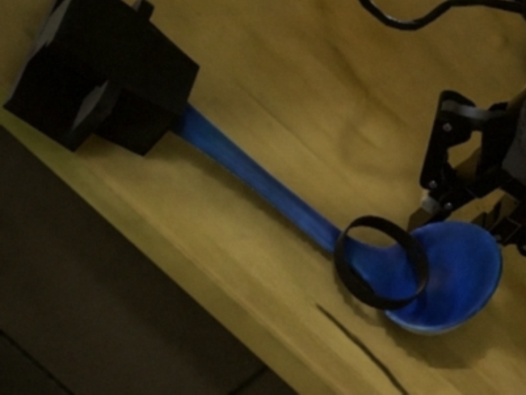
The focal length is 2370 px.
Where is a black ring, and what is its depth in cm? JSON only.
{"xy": [396, 234], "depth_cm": 141.1}
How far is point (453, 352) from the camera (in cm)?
141.9
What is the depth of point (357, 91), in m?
1.50
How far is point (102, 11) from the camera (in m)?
1.32
